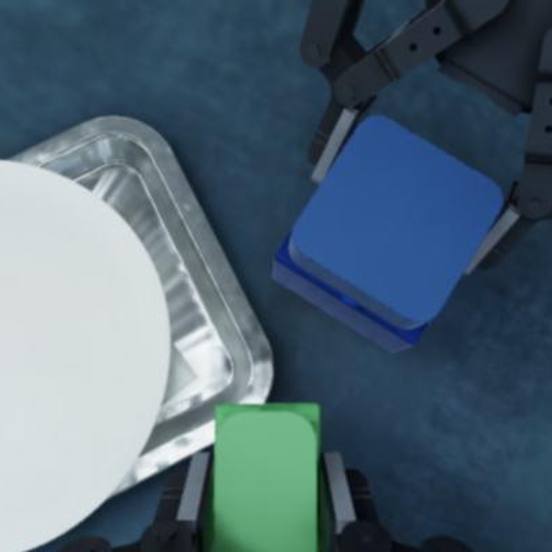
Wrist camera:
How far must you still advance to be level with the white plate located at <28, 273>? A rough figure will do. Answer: I'd say 0.16 m.
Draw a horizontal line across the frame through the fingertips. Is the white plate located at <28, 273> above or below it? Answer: The white plate located at <28, 273> appears above the fingertips in the frame.
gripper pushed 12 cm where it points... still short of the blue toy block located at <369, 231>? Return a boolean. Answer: False
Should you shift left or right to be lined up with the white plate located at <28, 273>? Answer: Pretty sure it's left.
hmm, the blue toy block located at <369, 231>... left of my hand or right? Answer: Right for the blue toy block located at <369, 231>.
